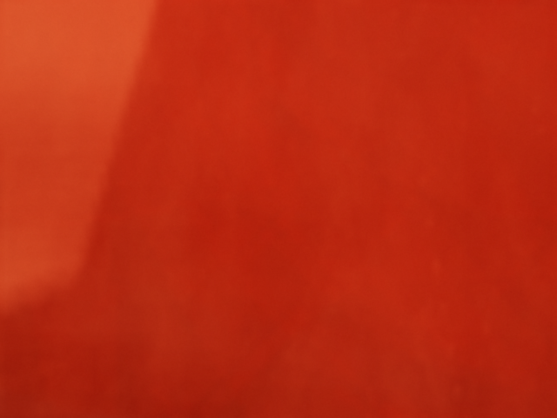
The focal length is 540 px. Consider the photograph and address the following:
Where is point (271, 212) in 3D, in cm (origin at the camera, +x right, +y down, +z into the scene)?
(-0.1, 0.0, 6.8)

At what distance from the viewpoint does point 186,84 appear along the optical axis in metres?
0.074

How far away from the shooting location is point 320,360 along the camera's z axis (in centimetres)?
6.1

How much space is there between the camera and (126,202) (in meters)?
0.065

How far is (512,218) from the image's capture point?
6.2 cm

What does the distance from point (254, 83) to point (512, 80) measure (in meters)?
0.034

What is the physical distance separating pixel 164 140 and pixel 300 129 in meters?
0.018

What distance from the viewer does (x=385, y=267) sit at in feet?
0.211

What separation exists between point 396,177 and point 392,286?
0.047 feet

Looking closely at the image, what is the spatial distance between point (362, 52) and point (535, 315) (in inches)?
1.68

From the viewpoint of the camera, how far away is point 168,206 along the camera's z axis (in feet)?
0.218

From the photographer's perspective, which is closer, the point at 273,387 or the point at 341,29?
the point at 273,387

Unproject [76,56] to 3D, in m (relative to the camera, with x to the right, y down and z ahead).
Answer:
(-0.026, -0.020, 0.070)

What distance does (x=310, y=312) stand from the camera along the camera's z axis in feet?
0.206

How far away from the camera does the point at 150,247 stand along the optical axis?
64 mm

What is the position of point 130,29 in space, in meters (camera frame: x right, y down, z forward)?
(-0.021, -0.025, 0.075)

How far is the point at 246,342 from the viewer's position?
6.1cm

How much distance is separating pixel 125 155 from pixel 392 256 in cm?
3.5
